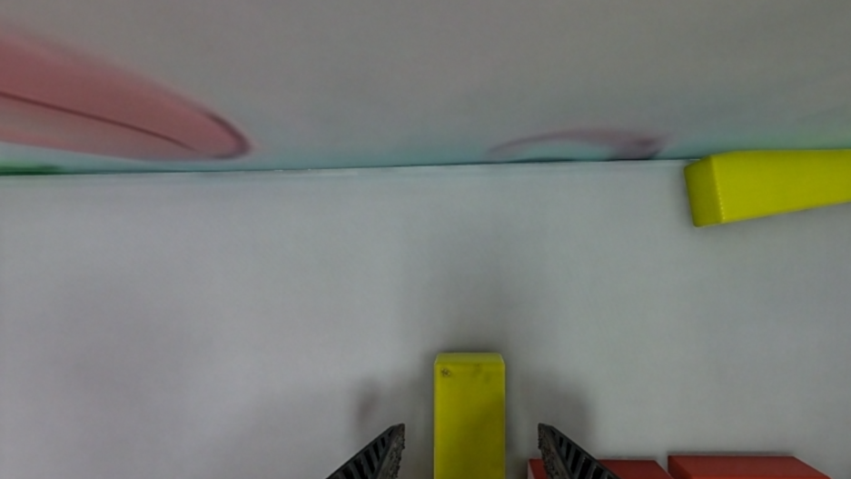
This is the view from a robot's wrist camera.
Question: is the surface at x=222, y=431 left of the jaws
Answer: yes

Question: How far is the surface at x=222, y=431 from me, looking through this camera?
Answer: The surface at x=222, y=431 sits about 13.0 cm away.

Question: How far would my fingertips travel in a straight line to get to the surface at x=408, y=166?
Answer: Approximately 11.3 cm.

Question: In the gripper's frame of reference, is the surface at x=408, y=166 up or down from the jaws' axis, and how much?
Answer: You'd move 8.4 cm up.

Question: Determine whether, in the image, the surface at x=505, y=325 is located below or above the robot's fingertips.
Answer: In the image, the surface at x=505, y=325 is above the robot's fingertips.

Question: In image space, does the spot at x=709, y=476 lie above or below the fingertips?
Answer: The spot at x=709, y=476 appears below the fingertips in the photo.

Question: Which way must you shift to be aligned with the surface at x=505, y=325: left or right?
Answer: From what I can see, right.

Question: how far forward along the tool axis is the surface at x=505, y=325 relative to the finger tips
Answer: Still 3.5 cm.

